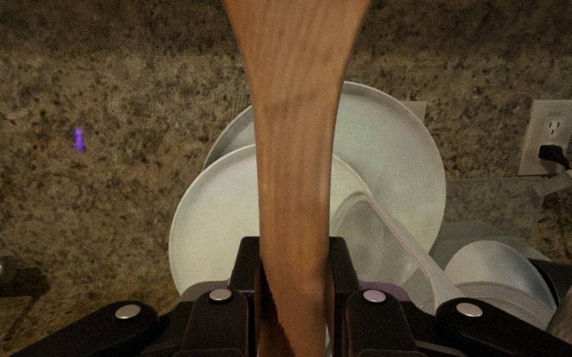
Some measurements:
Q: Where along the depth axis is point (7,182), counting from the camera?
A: 48.2 cm
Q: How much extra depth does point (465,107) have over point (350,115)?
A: 14.7 cm
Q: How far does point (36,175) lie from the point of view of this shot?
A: 48.3 cm
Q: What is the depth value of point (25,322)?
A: 47.4 cm
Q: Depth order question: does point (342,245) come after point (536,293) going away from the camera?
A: no
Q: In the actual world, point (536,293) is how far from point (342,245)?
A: 25.7 cm
